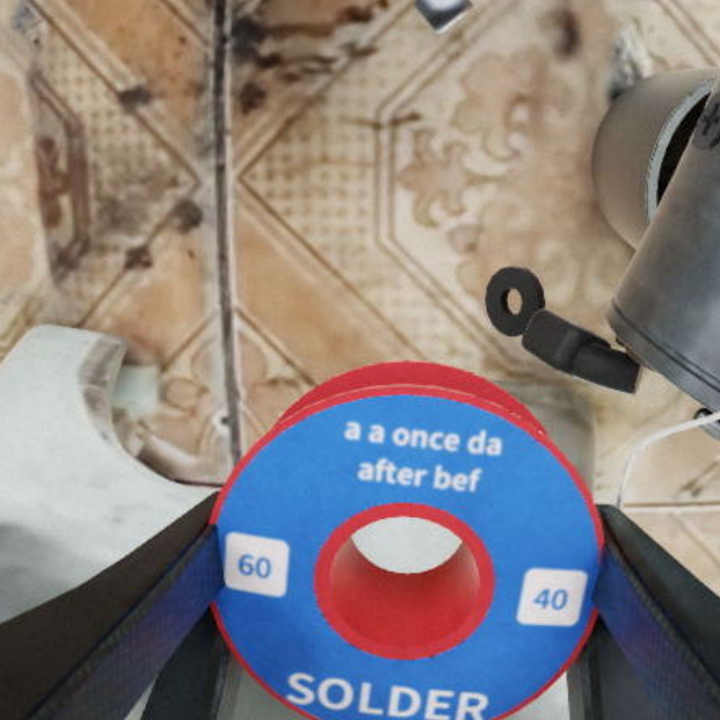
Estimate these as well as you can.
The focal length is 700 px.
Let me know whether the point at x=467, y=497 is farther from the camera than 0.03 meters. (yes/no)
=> Yes
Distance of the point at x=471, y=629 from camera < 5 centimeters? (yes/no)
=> No
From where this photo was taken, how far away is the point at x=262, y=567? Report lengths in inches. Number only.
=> 3
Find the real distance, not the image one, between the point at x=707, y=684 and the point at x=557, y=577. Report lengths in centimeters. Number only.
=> 3
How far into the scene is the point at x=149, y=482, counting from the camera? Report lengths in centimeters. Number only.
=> 22
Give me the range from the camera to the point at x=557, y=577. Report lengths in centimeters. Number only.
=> 8
